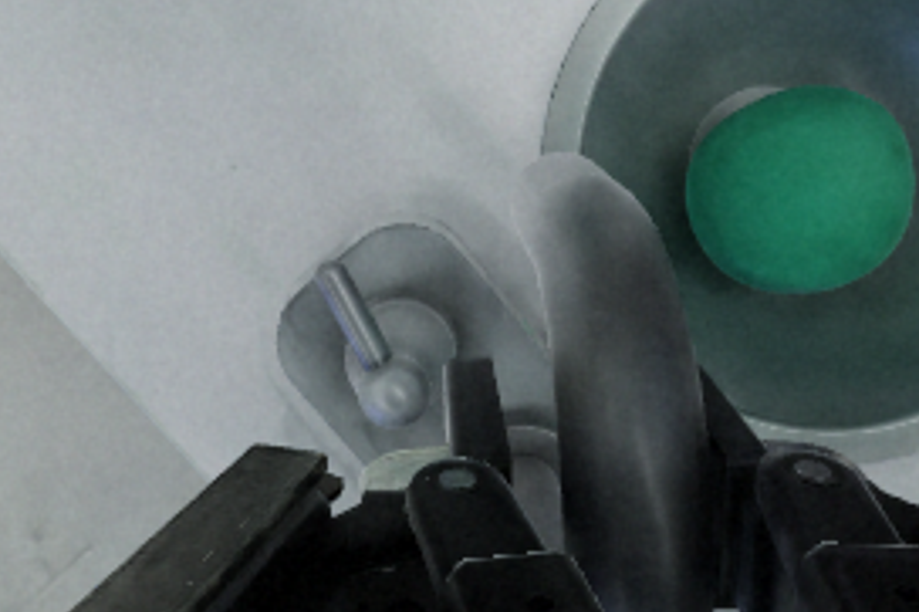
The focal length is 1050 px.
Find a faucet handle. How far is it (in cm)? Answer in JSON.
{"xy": [420, 329], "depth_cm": 25.1}
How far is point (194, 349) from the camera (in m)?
0.293
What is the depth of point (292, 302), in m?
0.275
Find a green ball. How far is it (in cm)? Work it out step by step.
Position in the image: (805, 214)
Edge pixels: (683, 189), (914, 189)
Size in the image = 914 − 683 = 231 px
Real size ≈ 6.4 cm
Depth = focal length × real size ÷ size in the image = 1050 × 6.4 ÷ 231 = 29.1 cm
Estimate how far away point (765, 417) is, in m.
0.294
